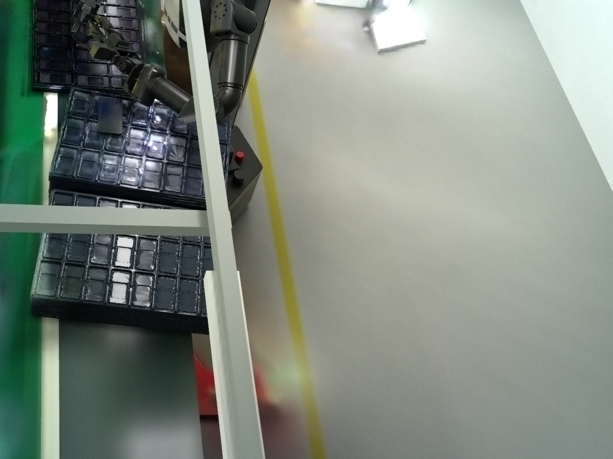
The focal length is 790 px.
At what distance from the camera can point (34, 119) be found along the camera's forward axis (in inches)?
107.54

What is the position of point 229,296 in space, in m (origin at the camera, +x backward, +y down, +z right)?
(-1.366, 0.115, -0.133)

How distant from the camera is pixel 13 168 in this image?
258.9 cm

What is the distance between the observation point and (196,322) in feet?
7.741

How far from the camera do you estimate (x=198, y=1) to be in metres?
1.808

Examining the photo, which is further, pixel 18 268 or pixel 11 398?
pixel 18 268

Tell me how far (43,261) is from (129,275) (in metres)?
0.246

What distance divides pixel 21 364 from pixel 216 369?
1.112m

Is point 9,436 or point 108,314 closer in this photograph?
point 9,436

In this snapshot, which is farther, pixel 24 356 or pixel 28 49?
pixel 28 49

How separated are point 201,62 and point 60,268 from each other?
2.971ft

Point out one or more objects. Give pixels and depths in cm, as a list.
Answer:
- dark phone (110, 110): 262.3 cm
- black tray grid (95, 70): 290.2 cm

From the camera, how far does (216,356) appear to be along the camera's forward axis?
1320 millimetres

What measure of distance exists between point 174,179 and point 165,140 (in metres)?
0.162

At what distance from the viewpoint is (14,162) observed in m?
2.602

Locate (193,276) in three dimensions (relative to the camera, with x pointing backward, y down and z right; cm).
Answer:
(-239.9, 14.1, -34.3)

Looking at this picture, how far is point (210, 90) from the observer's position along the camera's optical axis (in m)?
1.648

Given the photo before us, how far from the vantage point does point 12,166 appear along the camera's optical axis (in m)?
2.592
